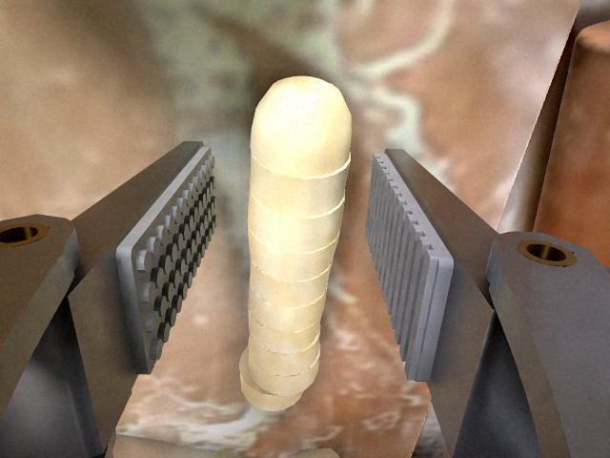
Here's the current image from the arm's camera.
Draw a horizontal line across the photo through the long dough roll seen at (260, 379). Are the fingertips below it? Nope.
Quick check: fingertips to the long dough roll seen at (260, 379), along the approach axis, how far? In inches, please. About 0.4 inches.
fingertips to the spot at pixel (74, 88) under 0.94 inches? Nope
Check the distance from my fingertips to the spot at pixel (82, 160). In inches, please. 2.4 inches from the fingertips.
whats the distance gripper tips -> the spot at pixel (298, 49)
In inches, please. I'd put it at 1.4 inches.
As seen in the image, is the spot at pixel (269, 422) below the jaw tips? Yep.
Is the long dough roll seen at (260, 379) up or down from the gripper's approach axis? It's down in the gripper's frame.
